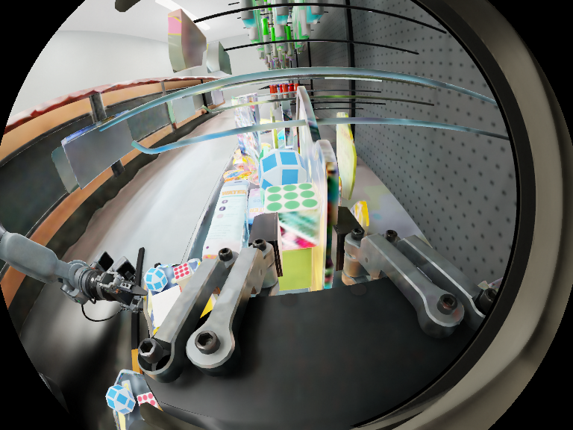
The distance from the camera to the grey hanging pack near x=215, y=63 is 23 cm.
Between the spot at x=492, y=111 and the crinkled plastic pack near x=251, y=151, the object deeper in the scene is the crinkled plastic pack near x=251, y=151.
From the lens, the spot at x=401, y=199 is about 45 cm away.
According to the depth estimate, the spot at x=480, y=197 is 20 cm from the camera.
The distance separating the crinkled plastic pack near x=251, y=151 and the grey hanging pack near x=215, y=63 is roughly 30 cm.
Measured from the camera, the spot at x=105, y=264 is 34 cm away.
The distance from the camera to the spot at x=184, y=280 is 30 cm.
